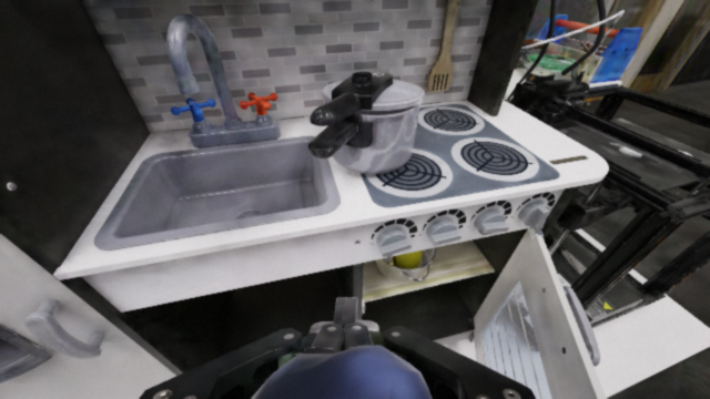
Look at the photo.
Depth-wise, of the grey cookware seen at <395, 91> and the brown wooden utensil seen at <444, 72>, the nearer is the grey cookware.
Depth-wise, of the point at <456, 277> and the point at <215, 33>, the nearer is the point at <215, 33>.
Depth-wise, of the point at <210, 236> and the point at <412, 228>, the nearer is the point at <210, 236>.
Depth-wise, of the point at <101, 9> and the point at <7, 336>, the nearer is the point at <7, 336>.
